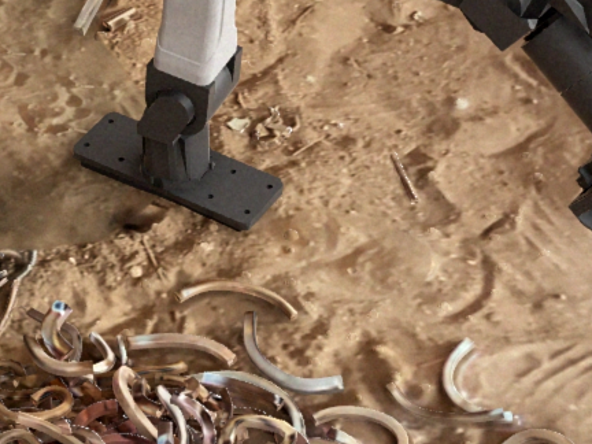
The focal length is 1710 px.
estimated depth of the point at (340, 158) - 5.4 ft
measured distance the point at (561, 15) to the point at (340, 158) - 1.3 ft
depth at the point at (561, 15) - 4.3 ft
larger camera distance the point at (182, 52) or the point at (459, 104) - The point at (459, 104)
camera depth of the point at (111, 132) - 5.4 ft
distance camera to the point at (315, 315) - 4.9 ft
the point at (211, 166) z distance from camera - 5.3 ft
